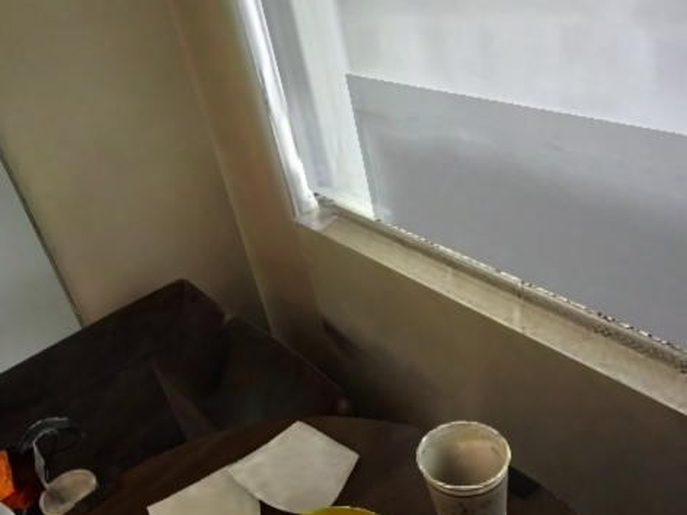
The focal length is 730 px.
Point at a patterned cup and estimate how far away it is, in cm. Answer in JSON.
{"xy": [469, 463], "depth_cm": 76.8}
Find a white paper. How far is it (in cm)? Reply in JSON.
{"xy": [275, 479], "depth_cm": 90.6}
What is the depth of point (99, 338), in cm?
193.4
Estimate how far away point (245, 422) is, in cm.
151.7
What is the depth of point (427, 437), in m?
0.744
